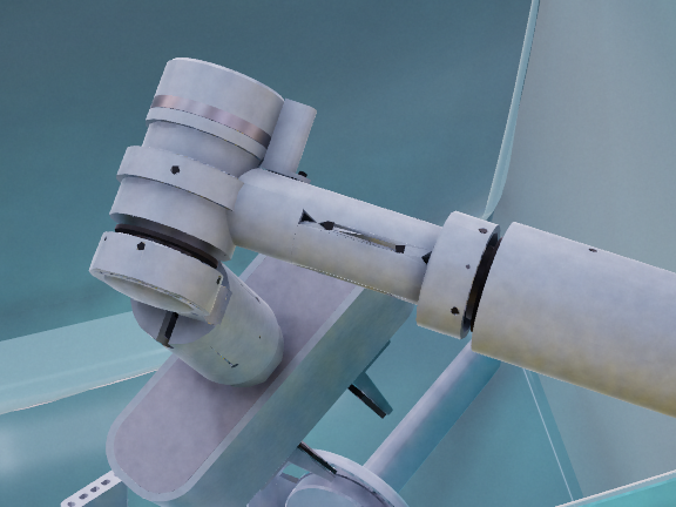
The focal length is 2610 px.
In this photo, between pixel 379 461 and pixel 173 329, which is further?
pixel 379 461

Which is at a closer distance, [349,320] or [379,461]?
[349,320]

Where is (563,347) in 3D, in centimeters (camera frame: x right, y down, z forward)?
(8.5, 3.6, 98.4)

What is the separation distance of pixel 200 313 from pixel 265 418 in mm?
138

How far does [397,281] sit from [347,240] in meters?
0.03

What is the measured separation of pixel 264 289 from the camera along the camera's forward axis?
1.16 metres

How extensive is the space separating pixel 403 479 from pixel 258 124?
48.0cm

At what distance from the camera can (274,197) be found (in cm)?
101.6

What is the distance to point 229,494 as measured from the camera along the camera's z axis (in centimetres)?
119.1

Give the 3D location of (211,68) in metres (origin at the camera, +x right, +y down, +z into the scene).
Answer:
(-0.049, -0.072, 1.020)

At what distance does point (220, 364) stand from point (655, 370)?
0.676 ft

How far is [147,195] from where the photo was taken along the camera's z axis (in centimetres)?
101.3

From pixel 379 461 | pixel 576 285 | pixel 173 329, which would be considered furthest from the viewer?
pixel 379 461

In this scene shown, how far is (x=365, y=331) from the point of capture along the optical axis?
1.19 metres

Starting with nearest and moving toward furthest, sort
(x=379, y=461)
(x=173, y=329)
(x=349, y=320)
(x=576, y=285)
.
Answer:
1. (x=576, y=285)
2. (x=173, y=329)
3. (x=349, y=320)
4. (x=379, y=461)

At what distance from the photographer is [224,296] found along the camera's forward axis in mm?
1056

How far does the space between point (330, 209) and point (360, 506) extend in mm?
412

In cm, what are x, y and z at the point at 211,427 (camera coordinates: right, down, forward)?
(-5.6, 7.7, 114.9)

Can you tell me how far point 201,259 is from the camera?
1029 mm

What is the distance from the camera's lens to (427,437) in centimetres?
147.5

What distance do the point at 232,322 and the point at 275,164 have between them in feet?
0.25

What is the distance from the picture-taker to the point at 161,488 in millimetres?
1147

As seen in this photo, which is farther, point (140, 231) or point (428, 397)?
point (428, 397)
